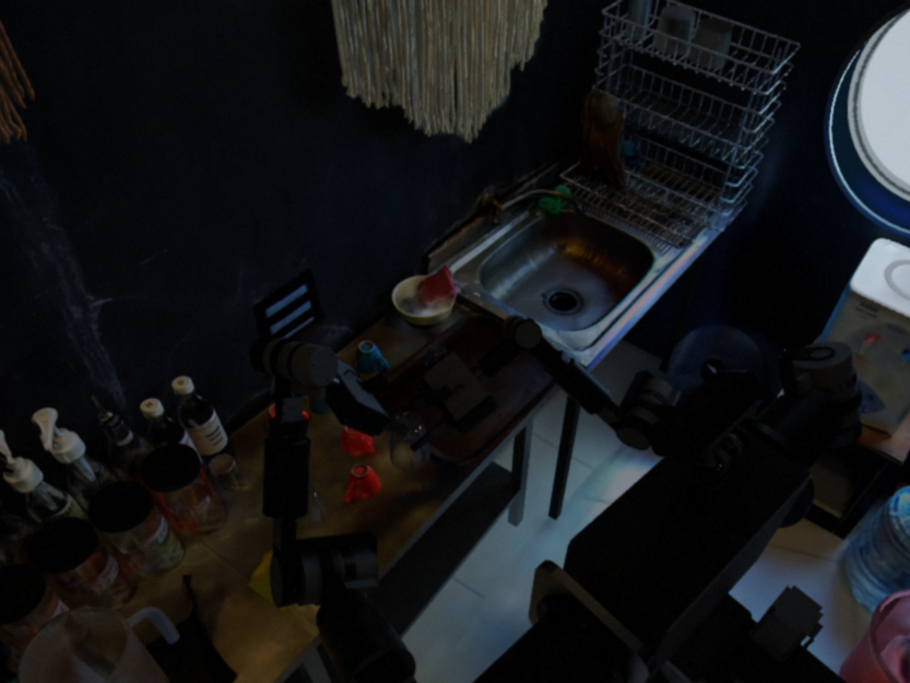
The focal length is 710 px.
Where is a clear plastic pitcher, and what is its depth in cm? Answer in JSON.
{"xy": [71, 648], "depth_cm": 105.2}
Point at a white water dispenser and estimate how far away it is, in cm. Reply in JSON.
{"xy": [884, 303], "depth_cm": 184.2}
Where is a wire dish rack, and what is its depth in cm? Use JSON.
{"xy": [624, 21], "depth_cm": 182.2}
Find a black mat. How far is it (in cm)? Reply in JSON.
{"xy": [179, 660], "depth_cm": 119.4}
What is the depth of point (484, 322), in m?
1.76
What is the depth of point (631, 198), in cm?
216.6
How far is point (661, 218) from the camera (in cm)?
211.6
